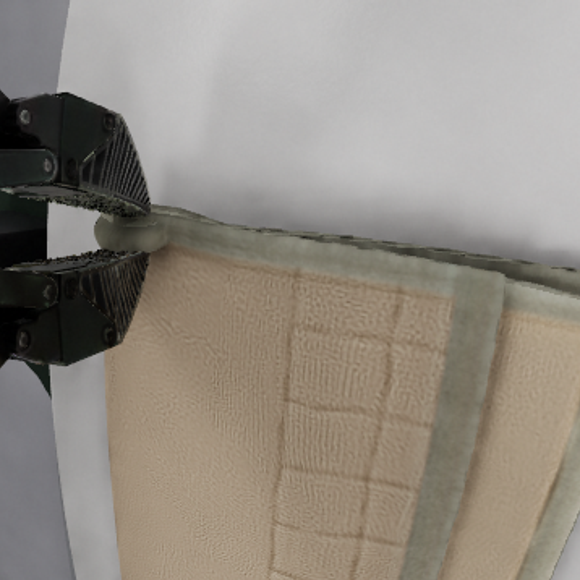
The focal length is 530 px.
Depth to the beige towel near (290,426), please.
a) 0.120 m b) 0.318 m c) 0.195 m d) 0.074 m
c
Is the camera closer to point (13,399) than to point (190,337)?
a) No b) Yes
a
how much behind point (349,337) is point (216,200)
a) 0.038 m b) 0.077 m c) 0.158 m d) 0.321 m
a
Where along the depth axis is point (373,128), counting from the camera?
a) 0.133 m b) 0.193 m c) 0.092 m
b
